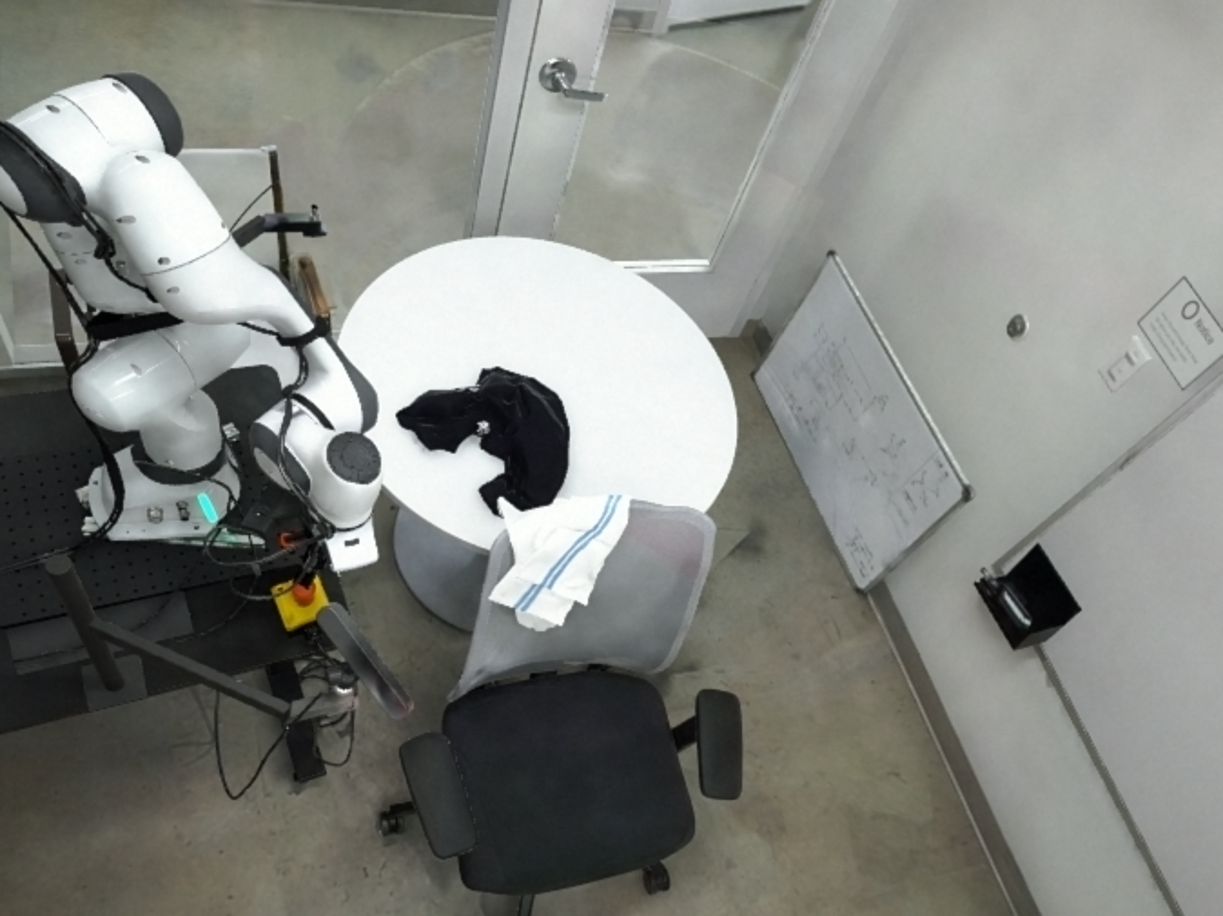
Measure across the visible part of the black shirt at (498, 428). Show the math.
Actual span ~ 30.5 cm
Edges: (455, 388), (560, 487)
Apparent span = sqrt((560 - 455)**2 + (487 - 388)**2) = 144 px
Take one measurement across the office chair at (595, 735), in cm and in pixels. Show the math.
Actual span ~ 60.4 cm
Edges: (461, 674), (733, 799)
Apparent span = sqrt((733 - 461)**2 + (799 - 674)**2) = 299 px
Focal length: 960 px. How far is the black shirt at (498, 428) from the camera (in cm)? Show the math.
Depth = focal length * actual span / apparent span = 960 * 30.5 / 144 = 203.3 cm
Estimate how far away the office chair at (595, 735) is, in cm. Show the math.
Depth = focal length * actual span / apparent span = 960 * 60.4 / 299 = 193.9 cm
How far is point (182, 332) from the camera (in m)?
1.295
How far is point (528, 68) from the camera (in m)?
2.227
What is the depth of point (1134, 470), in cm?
206.1
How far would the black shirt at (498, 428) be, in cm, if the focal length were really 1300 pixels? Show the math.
Depth = focal length * actual span / apparent span = 1300 * 30.5 / 144 = 275.3 cm
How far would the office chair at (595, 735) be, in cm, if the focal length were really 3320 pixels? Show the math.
Depth = focal length * actual span / apparent span = 3320 * 60.4 / 299 = 670.7 cm
